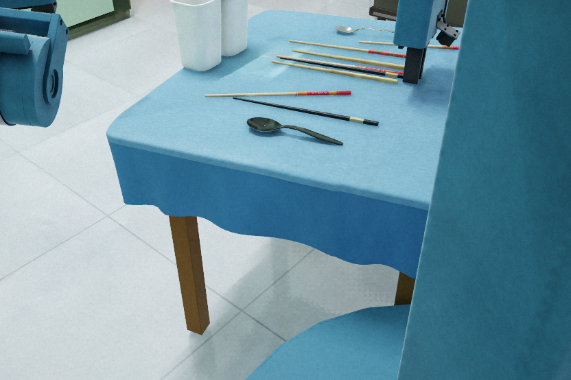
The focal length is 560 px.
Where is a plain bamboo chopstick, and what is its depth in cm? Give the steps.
Pixel: (339, 73)
Endpoints: (271, 61), (397, 82)
Size in pixels = √((397 − 271)² + (82 − 61)²) = 128 px
Real size ≈ 22.3 cm
Distance = focal length × real size / size in pixels = 560 × 22.3 / 128 = 97.6 cm
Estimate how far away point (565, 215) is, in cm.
26.5
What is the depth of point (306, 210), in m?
0.752
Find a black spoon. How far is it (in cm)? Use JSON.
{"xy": [264, 126], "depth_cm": 81.4}
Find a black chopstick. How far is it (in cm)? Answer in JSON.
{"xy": [320, 64], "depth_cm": 97.1}
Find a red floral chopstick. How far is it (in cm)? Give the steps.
Pixel: (330, 92)
Endpoints: (205, 96), (351, 92)
Size in pixels = √((351 − 205)² + (96 − 92)²) = 146 px
Real size ≈ 23.2 cm
Distance = focal length × real size / size in pixels = 560 × 23.2 / 146 = 89.0 cm
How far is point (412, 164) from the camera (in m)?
0.716
